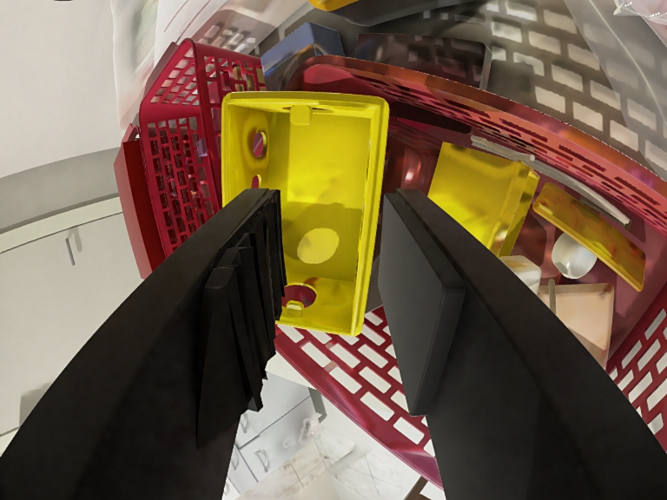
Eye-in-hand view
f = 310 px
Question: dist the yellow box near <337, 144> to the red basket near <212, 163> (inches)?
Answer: about 4.3 in

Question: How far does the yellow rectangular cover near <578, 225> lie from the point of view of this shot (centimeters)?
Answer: about 11.2 cm

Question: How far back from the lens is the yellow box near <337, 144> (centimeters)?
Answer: about 13.9 cm

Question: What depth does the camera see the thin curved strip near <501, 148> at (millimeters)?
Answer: about 123 mm

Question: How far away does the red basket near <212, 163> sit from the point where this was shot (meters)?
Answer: about 0.201 m

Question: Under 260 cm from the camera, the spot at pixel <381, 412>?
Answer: yes

